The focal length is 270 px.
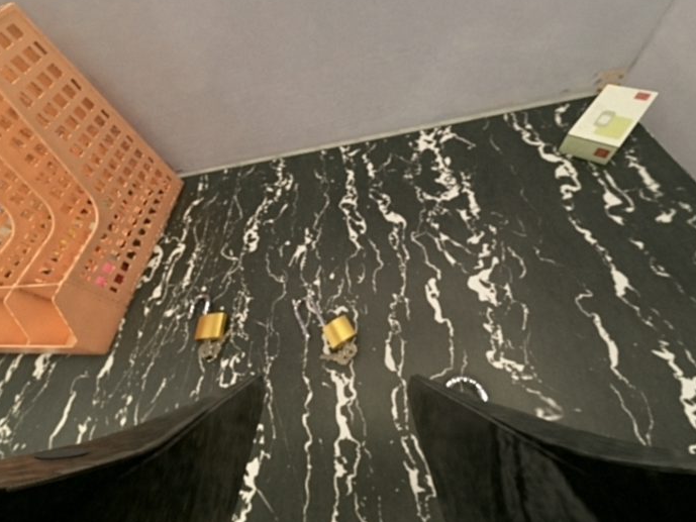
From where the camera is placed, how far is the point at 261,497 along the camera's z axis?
247 millimetres

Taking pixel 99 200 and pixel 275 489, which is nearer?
pixel 275 489

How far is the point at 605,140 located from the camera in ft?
1.125

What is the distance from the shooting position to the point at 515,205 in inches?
13.91

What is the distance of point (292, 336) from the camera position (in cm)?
31.9

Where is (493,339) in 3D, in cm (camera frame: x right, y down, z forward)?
(14.4, 7.8, 28.1)

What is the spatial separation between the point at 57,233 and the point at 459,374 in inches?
21.89

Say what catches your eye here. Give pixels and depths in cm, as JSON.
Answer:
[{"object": "orange compartment organizer", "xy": [37, 94], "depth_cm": 35.4}, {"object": "brass padlock", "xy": [206, 327], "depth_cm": 32.8}]

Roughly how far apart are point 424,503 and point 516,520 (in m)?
0.240

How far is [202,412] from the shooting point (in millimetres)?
59

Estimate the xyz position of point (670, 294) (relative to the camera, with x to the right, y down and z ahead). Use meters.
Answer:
(0.302, 0.031, 0.275)

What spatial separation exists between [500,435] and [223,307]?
1.190ft

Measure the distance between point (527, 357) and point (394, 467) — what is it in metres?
0.160

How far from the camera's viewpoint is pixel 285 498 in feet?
0.801

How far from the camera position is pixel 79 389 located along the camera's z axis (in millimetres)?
333

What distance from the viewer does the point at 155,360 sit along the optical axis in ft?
1.097

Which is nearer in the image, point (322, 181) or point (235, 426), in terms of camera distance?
point (235, 426)

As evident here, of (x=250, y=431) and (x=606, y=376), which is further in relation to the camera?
(x=606, y=376)
